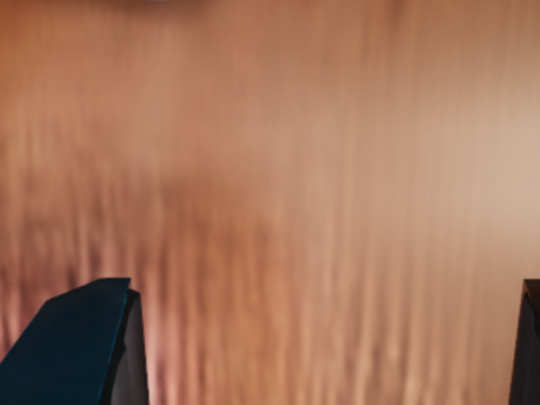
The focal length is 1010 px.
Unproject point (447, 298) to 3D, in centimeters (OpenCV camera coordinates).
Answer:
(3.7, 2.0, 21.1)

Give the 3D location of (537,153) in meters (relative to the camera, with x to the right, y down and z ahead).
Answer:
(0.056, -0.010, 0.209)

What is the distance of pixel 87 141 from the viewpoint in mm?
194

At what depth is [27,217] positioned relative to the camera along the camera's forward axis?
19.5 cm

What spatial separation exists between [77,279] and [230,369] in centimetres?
3.6

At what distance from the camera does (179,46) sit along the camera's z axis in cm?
19.4

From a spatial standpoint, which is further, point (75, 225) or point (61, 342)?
point (75, 225)

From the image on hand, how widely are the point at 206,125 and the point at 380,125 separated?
35mm

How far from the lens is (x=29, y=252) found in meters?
0.196

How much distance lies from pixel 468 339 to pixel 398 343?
1.5cm

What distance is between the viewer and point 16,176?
7.61 inches

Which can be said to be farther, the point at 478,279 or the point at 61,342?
the point at 478,279

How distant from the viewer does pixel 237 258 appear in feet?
0.665

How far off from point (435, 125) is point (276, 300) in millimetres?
48

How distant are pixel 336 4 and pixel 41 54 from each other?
57 mm

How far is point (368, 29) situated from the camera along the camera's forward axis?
199 millimetres

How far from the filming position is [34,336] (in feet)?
0.420

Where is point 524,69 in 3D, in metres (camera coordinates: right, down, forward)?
(0.052, -0.027, 0.206)

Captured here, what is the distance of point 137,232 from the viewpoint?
199mm

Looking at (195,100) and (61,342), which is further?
(195,100)
